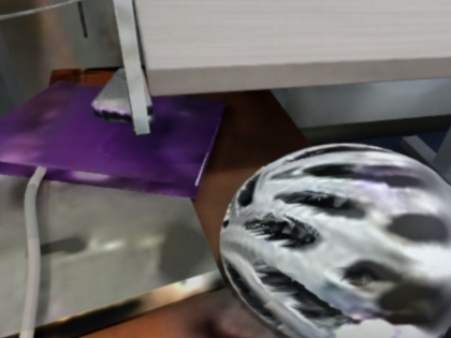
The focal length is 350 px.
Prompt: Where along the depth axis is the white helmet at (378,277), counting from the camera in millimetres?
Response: 267

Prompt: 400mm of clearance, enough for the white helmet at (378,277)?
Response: yes

